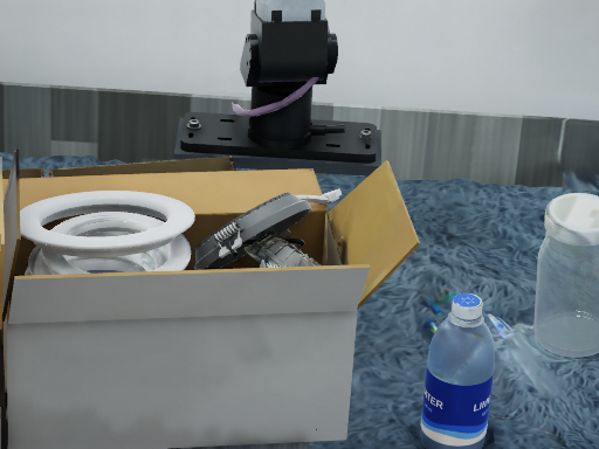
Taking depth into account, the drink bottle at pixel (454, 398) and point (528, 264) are 0.4 metres apart.
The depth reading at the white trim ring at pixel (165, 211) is 1.8 metres.
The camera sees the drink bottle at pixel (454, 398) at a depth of 2.2 metres.
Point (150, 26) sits 2.6 metres from the camera.
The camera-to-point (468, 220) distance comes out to 2.6 metres.
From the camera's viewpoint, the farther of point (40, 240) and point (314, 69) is point (314, 69).
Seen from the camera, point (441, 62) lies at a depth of 2.7 metres.
